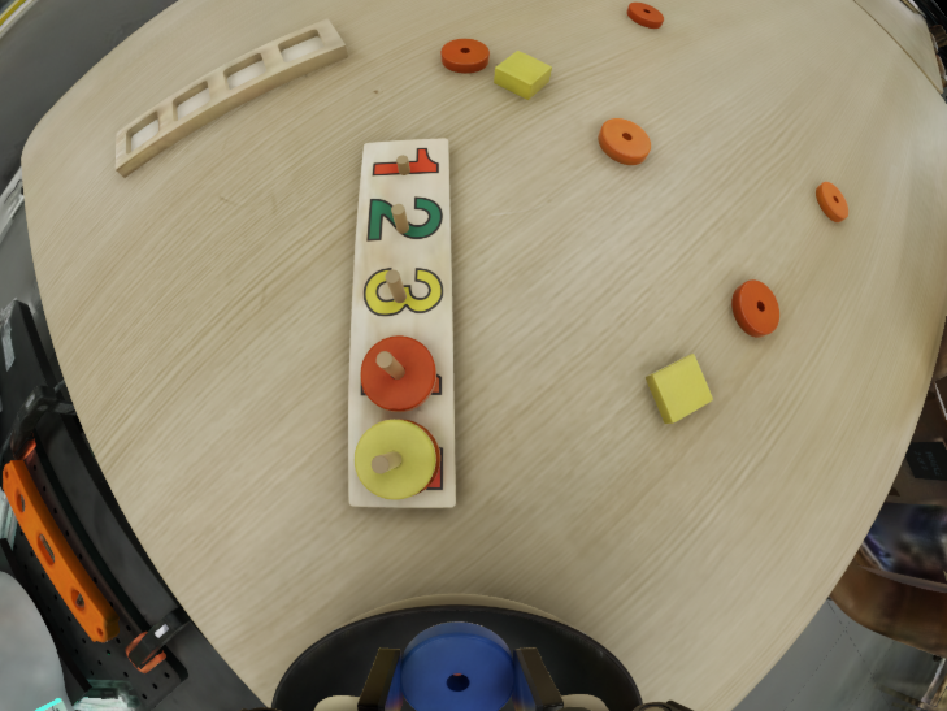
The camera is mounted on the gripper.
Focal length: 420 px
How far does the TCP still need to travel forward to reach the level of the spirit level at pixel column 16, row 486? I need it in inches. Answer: 4.8 inches.
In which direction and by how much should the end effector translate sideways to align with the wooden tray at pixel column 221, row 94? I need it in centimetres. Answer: 18.2 centimetres to the left.
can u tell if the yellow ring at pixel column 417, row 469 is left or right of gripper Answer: Left.
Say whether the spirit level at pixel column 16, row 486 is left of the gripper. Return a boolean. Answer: True
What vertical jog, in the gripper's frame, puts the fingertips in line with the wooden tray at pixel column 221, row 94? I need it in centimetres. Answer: 33.4 centimetres up.
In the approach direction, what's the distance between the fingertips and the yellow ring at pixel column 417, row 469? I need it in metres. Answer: 0.058 metres.
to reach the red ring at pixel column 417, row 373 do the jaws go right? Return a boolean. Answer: False
